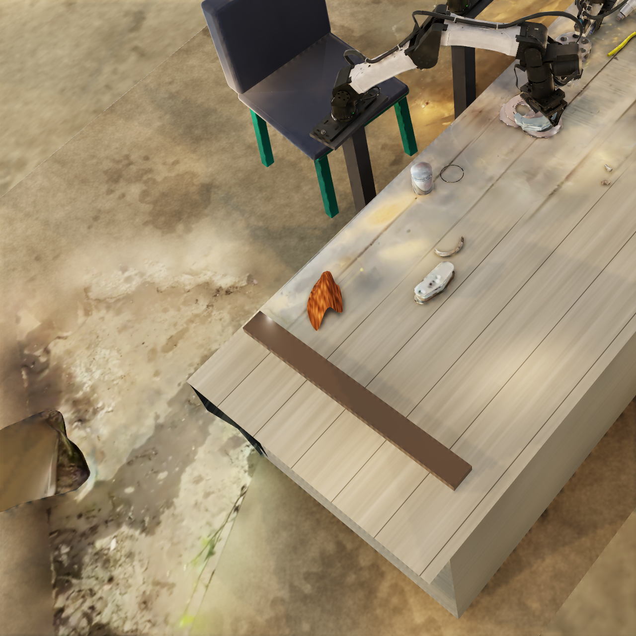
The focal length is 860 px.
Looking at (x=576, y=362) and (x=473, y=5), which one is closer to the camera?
(x=576, y=362)

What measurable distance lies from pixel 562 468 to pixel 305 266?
811 mm

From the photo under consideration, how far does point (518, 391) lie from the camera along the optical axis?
6.138 feet

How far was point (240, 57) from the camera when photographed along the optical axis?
276.0 cm

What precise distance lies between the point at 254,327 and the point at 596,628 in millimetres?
1115

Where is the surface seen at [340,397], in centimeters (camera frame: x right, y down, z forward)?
(4.9, 17.6, 191.3)

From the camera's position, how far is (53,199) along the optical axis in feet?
10.852

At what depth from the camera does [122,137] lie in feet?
11.217

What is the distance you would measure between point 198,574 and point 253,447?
0.384m

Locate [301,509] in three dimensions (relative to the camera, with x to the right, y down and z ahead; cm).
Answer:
(-4.5, 53.3, 241.0)

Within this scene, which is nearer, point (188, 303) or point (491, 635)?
point (491, 635)

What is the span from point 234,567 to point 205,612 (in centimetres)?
13.8

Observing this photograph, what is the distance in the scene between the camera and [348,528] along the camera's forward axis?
7.726 feet

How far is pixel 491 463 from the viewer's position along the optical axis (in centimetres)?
179.8

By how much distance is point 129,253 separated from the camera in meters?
3.099

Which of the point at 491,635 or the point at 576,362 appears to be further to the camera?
the point at 491,635

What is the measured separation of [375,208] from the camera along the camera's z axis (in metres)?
2.198
